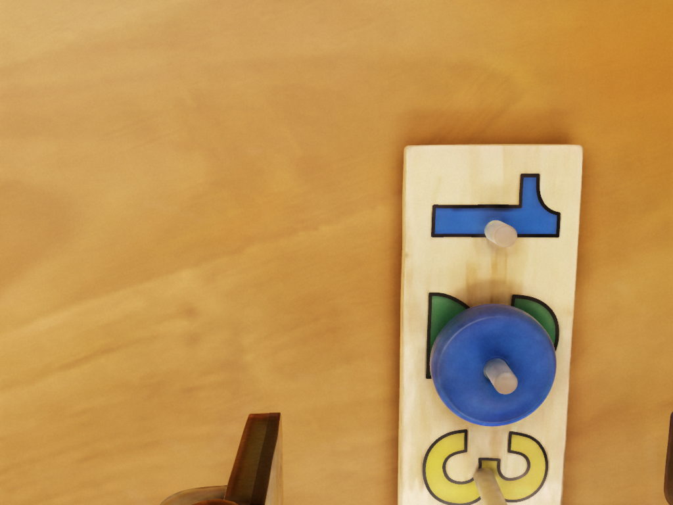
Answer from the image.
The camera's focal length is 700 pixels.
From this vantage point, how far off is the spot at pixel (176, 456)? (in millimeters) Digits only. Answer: 238
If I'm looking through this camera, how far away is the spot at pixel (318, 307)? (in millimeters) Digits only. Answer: 230
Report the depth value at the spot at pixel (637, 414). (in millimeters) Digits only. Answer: 240
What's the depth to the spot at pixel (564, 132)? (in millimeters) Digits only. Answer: 221
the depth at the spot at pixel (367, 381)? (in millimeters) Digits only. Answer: 235
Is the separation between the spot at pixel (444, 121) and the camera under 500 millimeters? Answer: Yep
